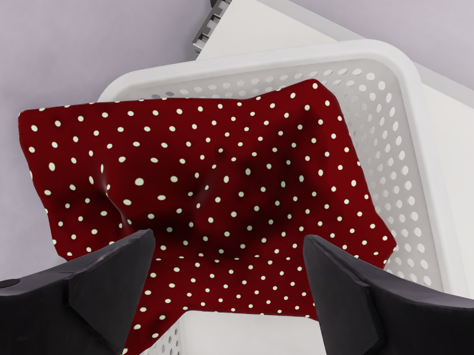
**Straight-line distance, gripper fingertips to the white plastic basket at (412,100)?**
18.5 cm

**I need the approach-axis distance from the fingertips to the point at (184,306).**
0.9 cm

**How far apart are the jaw tips and the point at (468,193)?**
31.3 cm

**What's the sideways correction so the jaws line up with the point at (412,105)?**
13.9 cm to the right

**fingertips to the point at (412,105), forward component along the approach axis only?**
11.9 cm

